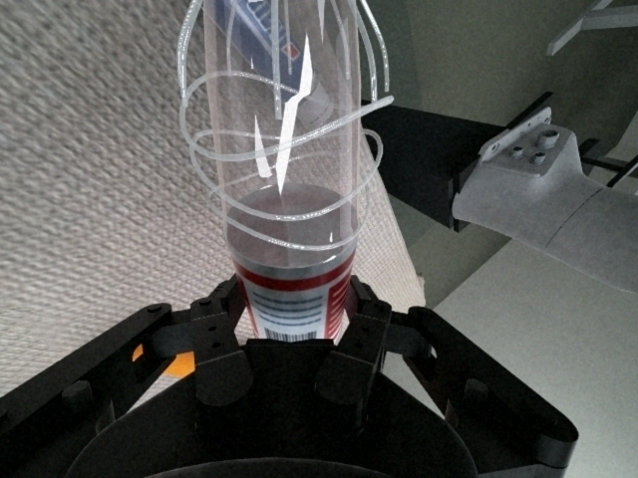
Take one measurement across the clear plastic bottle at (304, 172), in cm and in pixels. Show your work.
Actual span ≈ 5.4 cm
Edge pixels: (197, 172), (374, 172)
Span in pixels = 374 − 197 = 177 px
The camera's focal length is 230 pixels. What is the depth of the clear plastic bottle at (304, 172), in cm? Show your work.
Depth = focal length × actual span / span in pixels = 230 × 5.4 / 177 = 7.0 cm
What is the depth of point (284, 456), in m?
0.05
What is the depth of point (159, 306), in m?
0.10
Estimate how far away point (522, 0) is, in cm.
112.3
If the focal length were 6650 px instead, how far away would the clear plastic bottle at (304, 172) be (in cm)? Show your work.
Depth = focal length × actual span / span in pixels = 6650 × 5.4 / 177 = 202.9 cm
